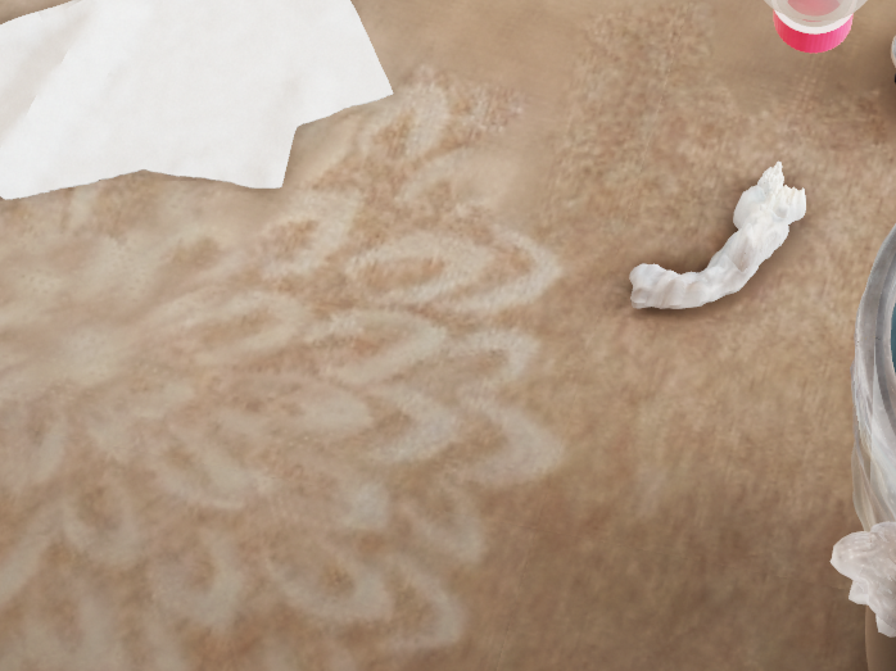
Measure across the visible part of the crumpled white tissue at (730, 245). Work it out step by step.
Real size ≈ 8.8 cm
Endpoints: (650, 306), (804, 191)
Size in the image = √((804 - 650)² + (306 - 191)²) = 192 px
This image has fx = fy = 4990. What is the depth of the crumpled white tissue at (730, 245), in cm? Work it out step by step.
Distance = focal length × real size / size in the image = 4990 × 8.8 / 192 = 228.7 cm
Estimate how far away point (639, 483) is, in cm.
221.6
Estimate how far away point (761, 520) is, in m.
2.204
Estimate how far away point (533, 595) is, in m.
2.185
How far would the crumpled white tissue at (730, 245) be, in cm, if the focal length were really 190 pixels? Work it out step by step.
Distance = focal length × real size / size in the image = 190 × 8.8 / 192 = 8.7 cm
